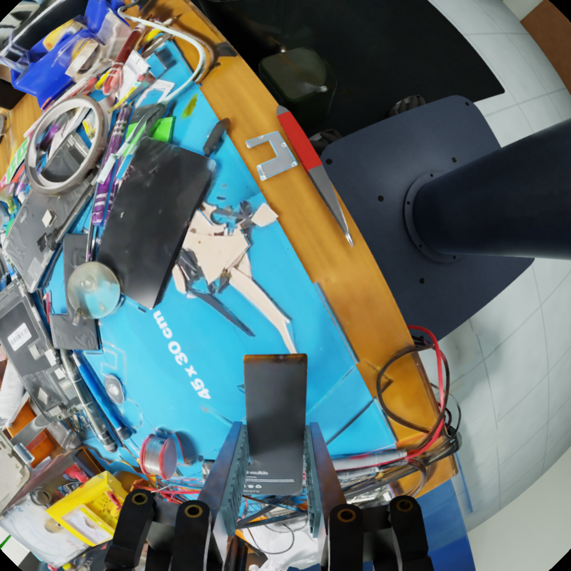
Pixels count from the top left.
camera distance the spot at x=264, y=16 minus the blue screwdriver seen at x=88, y=376: 24.8 centimeters
camera distance the spot at x=313, y=19 minus the black phone screen panel seen at x=173, y=171: 48.5 centimeters
camera distance the spot at x=519, y=262 minus the red tweezers seen at x=318, y=172: 33.6 centimeters
farther from camera (the white flat packet seen at x=134, y=67 vs the spot at x=63, y=387): the spot at x=63, y=387
the spot at x=156, y=208 range from camera: 16.2 centimeters
the blue screwdriver seen at x=88, y=376 distance from the black phone screen panel seen at x=173, y=171: 18.1 centimeters
3D distance between the spot at x=264, y=16 and the red tweezers seen at x=318, y=172: 65.9 centimeters
